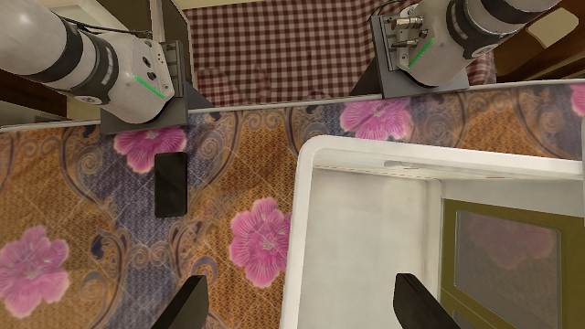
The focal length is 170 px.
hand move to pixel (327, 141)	Right: 31 millimetres, up: 66 millimetres, forward: 87 millimetres.
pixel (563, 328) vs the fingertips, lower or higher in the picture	Lower.
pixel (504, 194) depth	281 millimetres.
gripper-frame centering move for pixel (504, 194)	Right: 348 millimetres, down: 24 millimetres.
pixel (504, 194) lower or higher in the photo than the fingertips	Higher.
